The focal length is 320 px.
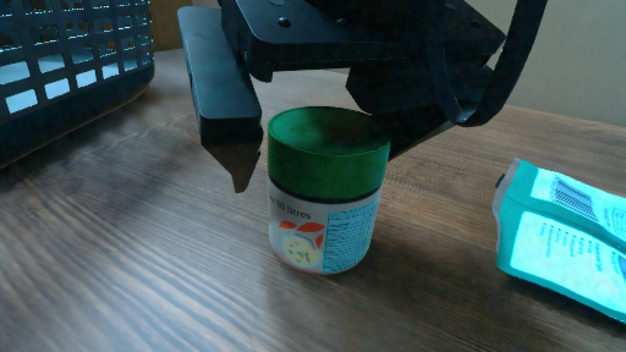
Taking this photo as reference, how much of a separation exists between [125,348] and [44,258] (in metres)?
0.090

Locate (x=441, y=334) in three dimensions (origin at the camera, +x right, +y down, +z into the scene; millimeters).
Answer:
(66, 81, 165)

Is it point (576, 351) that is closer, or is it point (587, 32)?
point (576, 351)

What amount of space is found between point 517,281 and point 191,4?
0.804 m

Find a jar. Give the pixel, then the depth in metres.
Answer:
(302, 223), 0.170 metres

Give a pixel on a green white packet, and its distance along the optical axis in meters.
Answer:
(538, 247), 0.201 meters

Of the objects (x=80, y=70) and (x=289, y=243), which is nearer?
(x=289, y=243)

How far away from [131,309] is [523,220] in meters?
0.247

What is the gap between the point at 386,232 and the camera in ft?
0.756

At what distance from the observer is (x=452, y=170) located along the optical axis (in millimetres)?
316

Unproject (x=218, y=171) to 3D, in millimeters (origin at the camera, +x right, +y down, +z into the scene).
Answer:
(-84, -4, 289)

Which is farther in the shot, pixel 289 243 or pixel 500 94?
pixel 289 243

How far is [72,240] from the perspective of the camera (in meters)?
0.207

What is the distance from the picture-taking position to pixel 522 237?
0.211m

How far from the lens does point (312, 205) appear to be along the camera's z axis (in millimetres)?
163

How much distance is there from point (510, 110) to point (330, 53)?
19.40 inches

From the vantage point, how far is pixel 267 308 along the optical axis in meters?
0.172

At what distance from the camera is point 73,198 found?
0.243 m

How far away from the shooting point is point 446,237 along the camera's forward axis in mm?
230
